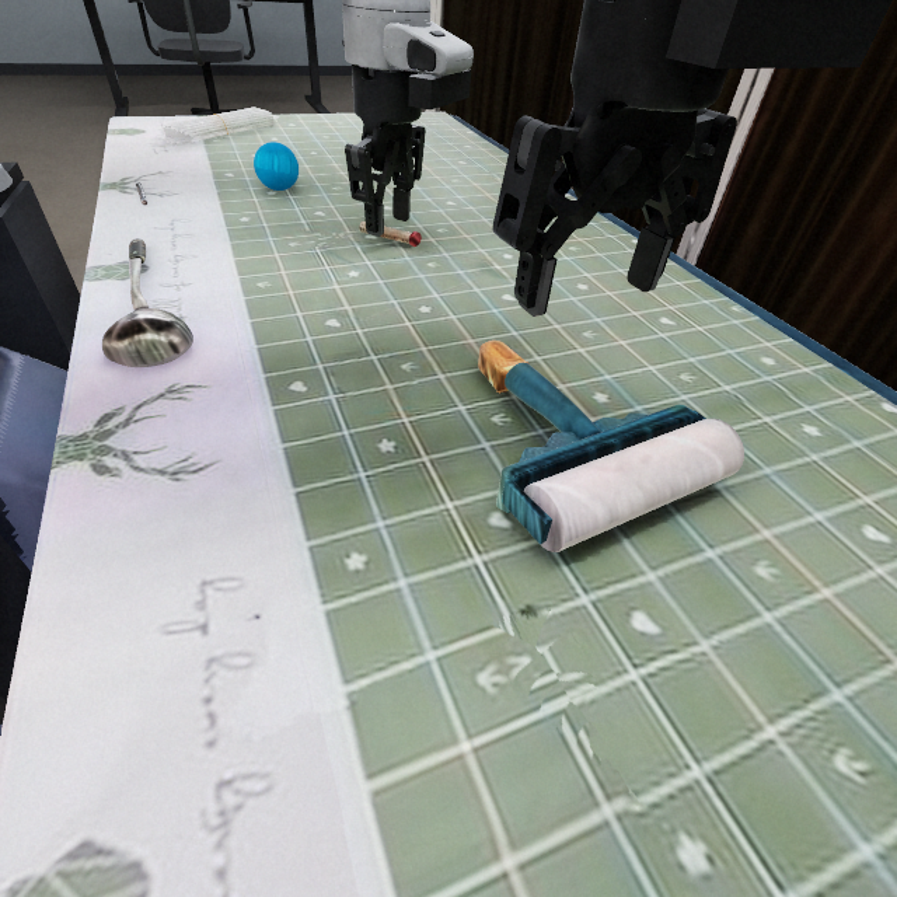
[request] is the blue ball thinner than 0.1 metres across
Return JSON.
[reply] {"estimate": true}
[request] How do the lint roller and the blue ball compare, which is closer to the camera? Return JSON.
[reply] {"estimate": "lint roller"}
